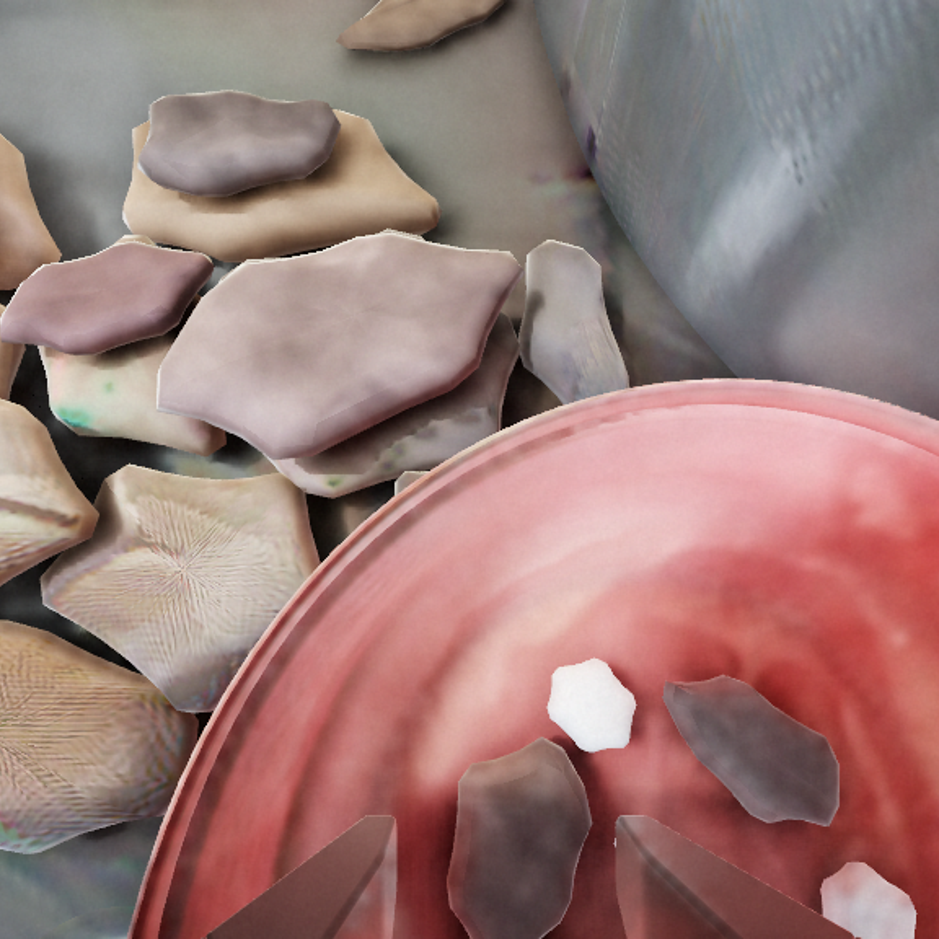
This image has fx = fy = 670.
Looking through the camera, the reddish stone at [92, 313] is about 10.2 cm away.
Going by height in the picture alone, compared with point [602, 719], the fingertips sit lower.
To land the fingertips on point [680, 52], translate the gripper 2.6 cm to the right, 11.2 cm up and 0.8 cm forward.
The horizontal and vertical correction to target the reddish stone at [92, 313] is 6.2 cm to the left and 7.5 cm up.
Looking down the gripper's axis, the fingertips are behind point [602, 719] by 1.5 cm.
